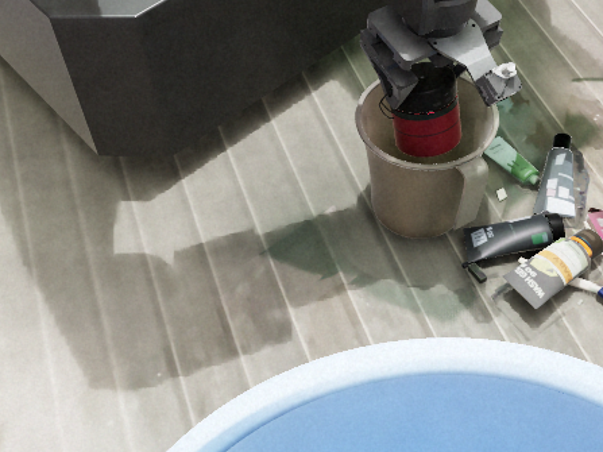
Input: what is distance of the black tube at [536, 235] to the camera
Output: ~35.9 inches
Input: Estimate the distance that separates point [294, 352] and the black tube at [536, 235].
Output: ~11.2 inches
Input: Can you tell how much farther the camera is from point [350, 107] than from point [371, 342]?
Output: ~7.7 inches
Input: Along the viewing direction, how far away is the red cylinder at [412, 138]?
Output: ~32.7 inches
Input: Please tell me the depth of point [290, 223] as seen from the camera.
Output: ~38.3 inches
Input: Could you estimate how far point [294, 352] is from the camera?
Output: ~34.4 inches
Input: From this vantage point, how far off is point [341, 305]?
Output: ~35.6 inches
